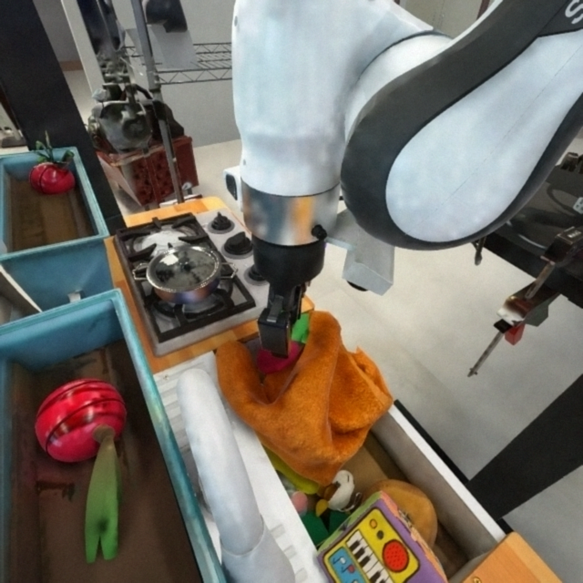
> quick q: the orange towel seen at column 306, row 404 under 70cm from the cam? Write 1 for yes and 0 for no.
1
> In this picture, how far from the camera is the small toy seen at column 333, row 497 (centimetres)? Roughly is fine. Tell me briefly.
Roughly 38cm from the viewpoint.
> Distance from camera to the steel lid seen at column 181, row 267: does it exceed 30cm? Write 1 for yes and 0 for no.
1
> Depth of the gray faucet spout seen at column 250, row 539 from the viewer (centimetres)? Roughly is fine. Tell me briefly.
Roughly 15cm from the viewpoint.
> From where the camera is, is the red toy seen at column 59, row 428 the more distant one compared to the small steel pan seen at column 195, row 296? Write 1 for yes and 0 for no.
0
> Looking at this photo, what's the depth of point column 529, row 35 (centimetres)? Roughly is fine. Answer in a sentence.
Point column 529, row 35 sits about 13cm away.
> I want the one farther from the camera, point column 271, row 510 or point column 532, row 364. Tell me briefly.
Point column 532, row 364, I'd say.
